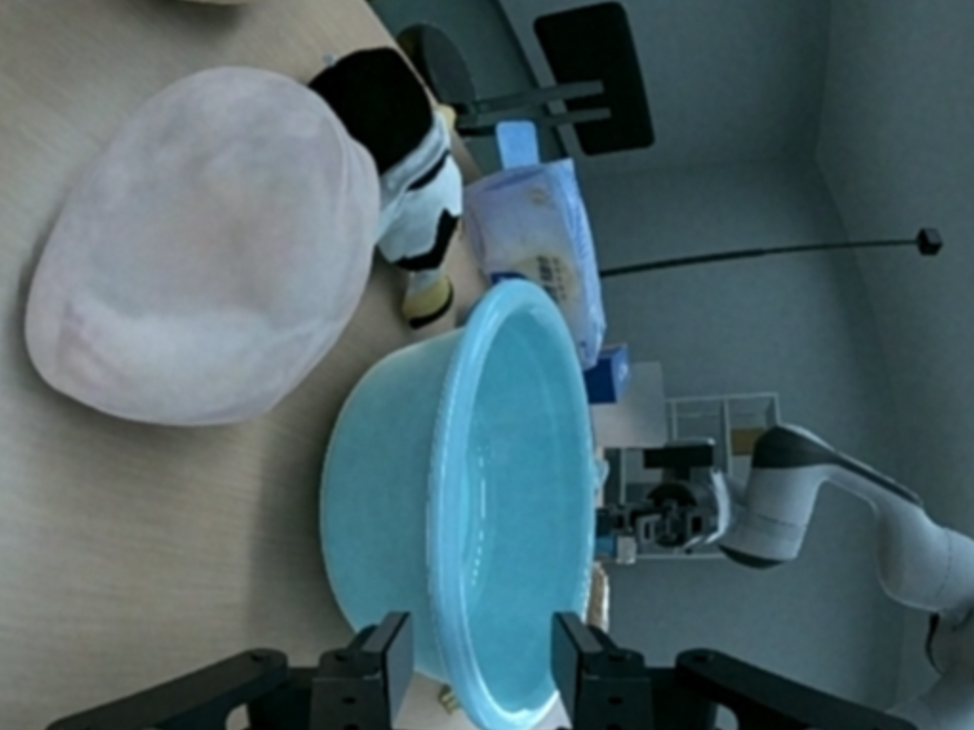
To center the light blue bowl at 471,540 on the tool axis, the gripper moves 0.8 cm to the left and 0.1 cm up.
Reaching the point at 521,248 means the fingers travel 3.3 cm to the right, 23.6 cm up and 21.3 cm forward.
Measured left/right from the fingertips, the point at 307,546 sits 7.9 cm to the left.
To be level with the point at 307,546, the gripper must still advance 6.5 cm.
Seen from the wrist camera, the point at 498,374 sits off the gripper axis vertically, at 12.0 cm up.
The fingertips would draw level with the light blue bowl at 471,540 after a forward move of 21.6 cm.
Relative to the end effector, the point at 498,374 falls on the right.
